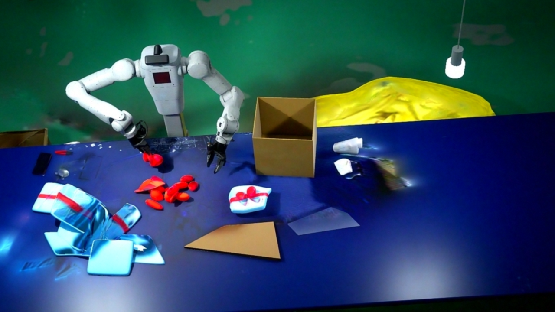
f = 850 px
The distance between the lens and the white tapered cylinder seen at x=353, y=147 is 4.63 meters.
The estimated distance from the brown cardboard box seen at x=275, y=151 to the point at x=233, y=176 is 0.32 meters.
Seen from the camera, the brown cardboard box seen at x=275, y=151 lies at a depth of 4.46 meters.
